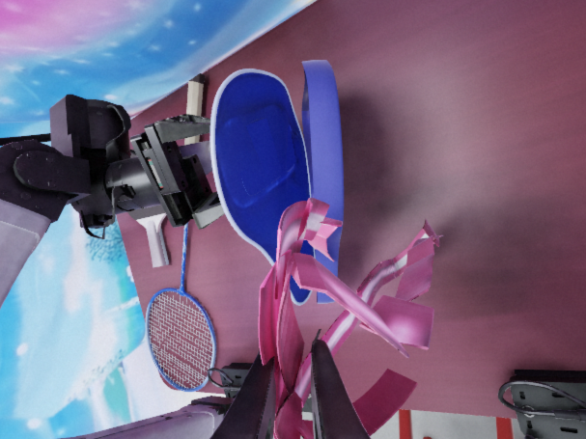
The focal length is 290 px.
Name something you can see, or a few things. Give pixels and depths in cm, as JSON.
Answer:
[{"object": "blue racket bag", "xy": [248, 121], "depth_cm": 28.8}, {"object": "badminton racket", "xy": [153, 355], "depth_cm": 67.9}, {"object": "pink ribbon", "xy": [282, 337], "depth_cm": 8.1}]

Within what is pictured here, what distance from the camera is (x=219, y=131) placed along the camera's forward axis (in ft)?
0.81

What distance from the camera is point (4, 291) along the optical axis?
0.23m

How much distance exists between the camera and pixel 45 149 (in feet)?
0.88

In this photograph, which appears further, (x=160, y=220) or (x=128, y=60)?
(x=160, y=220)

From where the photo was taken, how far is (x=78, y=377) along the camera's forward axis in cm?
58.1

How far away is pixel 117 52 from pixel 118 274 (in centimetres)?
51.4

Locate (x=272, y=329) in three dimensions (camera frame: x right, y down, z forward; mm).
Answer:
(-6, 32, 85)

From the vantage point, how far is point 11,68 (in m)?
0.35

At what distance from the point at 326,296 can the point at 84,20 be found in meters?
0.37

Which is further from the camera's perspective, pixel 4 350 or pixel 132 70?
pixel 4 350

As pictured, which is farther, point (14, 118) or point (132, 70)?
point (14, 118)

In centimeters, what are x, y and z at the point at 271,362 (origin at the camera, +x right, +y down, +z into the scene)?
(-0.6, 4.1, 8.4)

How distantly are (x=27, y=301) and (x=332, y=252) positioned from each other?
23.65 inches

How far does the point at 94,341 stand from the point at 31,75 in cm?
51.1

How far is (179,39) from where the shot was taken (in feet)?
1.12

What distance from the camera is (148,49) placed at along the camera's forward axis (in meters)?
0.35

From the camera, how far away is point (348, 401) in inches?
2.60
